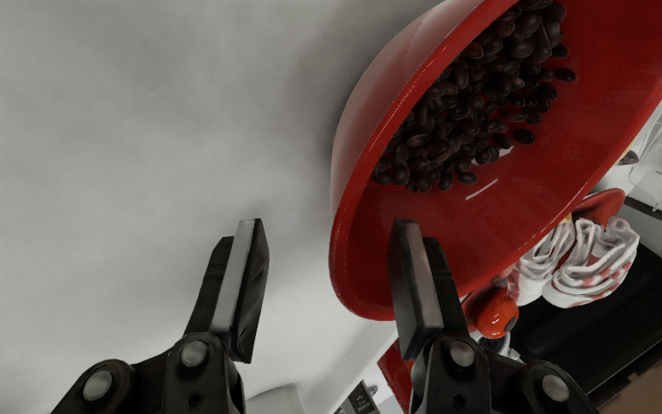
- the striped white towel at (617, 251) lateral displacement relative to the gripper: 0.282 metres right
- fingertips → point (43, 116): 0.089 metres
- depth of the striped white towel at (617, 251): 0.321 metres
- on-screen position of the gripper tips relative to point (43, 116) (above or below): below
